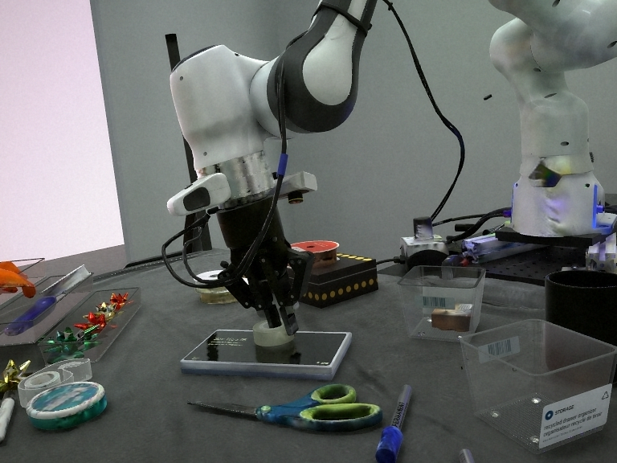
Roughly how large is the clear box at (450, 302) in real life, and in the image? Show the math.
Actual span ≈ 11.0 cm
Endpoints: (400, 298), (481, 305)
Apparent span = √((481 - 400)² + (305 - 298)²) = 81 px
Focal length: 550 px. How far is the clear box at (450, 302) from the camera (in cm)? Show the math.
Depth = focal length · actual span / apparent span = 550 · 11.0 / 81 = 74.7 cm
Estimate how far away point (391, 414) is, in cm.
55.1
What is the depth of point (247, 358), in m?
0.678
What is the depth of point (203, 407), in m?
0.587
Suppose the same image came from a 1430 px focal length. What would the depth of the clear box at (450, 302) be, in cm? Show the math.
Depth = focal length · actual span / apparent span = 1430 · 11.0 / 81 = 194.2 cm
